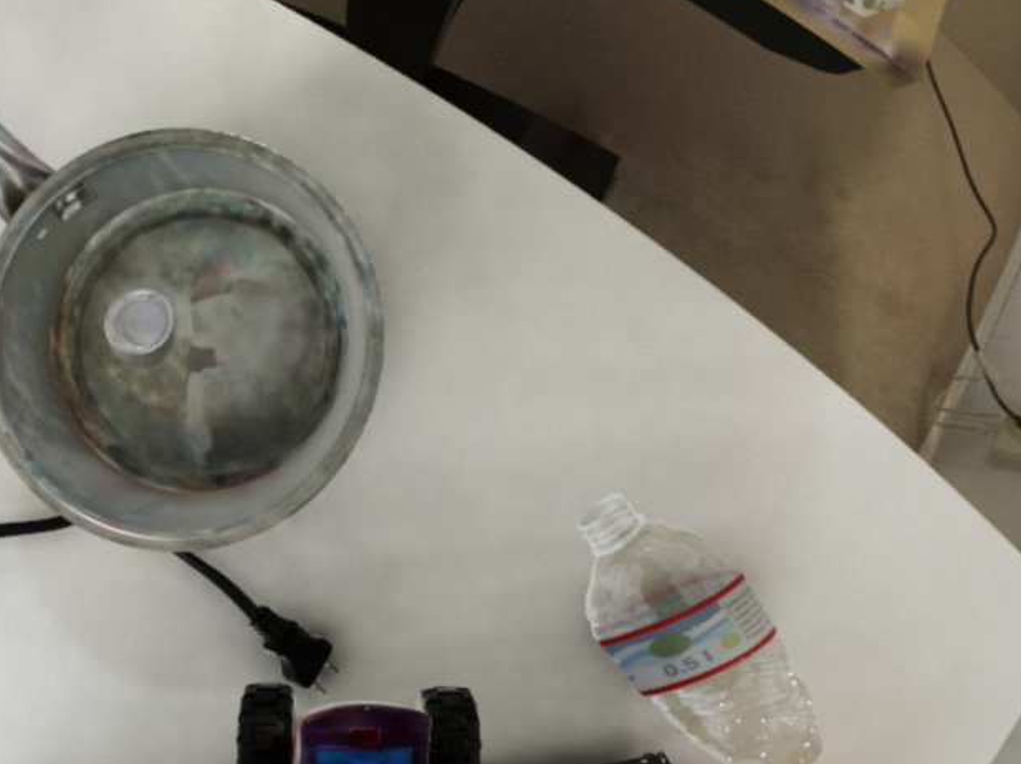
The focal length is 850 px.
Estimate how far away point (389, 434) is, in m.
0.388
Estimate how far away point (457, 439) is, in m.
0.392
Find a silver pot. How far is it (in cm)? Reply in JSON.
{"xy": [129, 444], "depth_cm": 36.8}
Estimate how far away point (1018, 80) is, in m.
1.177
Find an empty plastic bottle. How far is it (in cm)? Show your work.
Location: (750, 693)
Edge pixels: (635, 689), (754, 593)
Size in pixels = √((754 − 635)² + (689 − 593)²) = 153 px
True size ≈ 7.3 cm
Depth = focal length × true size / size in pixels = 850 × 7.3 / 153 = 40.6 cm
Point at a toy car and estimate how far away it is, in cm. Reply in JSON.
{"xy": [345, 756], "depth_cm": 15.5}
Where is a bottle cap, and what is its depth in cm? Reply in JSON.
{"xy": [129, 311], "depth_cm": 35.6}
